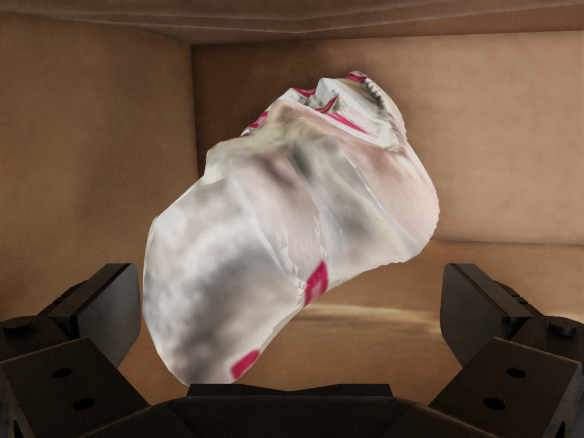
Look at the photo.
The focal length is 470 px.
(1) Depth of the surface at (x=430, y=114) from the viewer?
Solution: 9.5 inches
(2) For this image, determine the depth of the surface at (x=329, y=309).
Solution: 7.4 inches
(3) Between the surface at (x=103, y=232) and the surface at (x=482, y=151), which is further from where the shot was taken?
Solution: The surface at (x=482, y=151)
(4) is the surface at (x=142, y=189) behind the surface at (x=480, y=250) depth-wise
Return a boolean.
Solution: False
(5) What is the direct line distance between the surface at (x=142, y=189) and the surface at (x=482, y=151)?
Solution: 6.5 inches
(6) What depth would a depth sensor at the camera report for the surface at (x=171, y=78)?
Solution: 9.2 inches
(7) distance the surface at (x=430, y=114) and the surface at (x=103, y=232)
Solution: 6.5 inches
